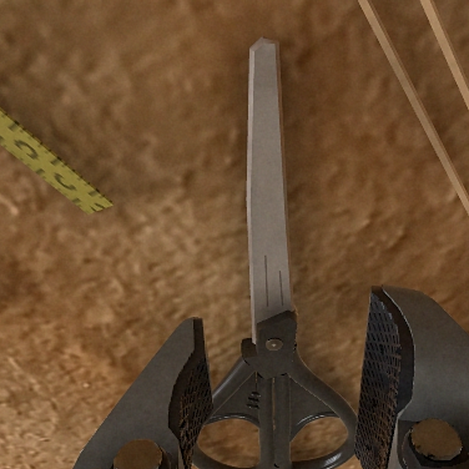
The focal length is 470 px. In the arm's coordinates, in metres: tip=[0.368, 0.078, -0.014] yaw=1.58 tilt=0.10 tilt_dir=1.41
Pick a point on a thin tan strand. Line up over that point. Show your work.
Thin tan strand: at (440, 38)
Going straight down, the gripper lands at: (283, 308)
Gap right in the picture ≈ 0.036 m
Gap up in the picture ≈ 0.071 m
Picture right, in the arm's axes = (cos(yaw), sin(yaw)) = (cos(1.58), sin(1.58)) = (-0.009, 1.000)
Picture up, in the arm's axes = (-sin(yaw), cos(yaw)) = (-1.000, -0.009)
Move = gap right * picture right + gap up * picture up = 0.036 * (-0.009, 1.000) + 0.071 * (-1.000, -0.009) = (-0.071, 0.035) m
Target = tip + move = (0.368, 0.078) + (-0.071, 0.035) = (0.297, 0.113) m
Distance to move = sqrt((-0.071)^2 + 0.035^2) = 0.079 m
Lined up before moving (within 0.02 m)? 0.079 >= 0.02, so no
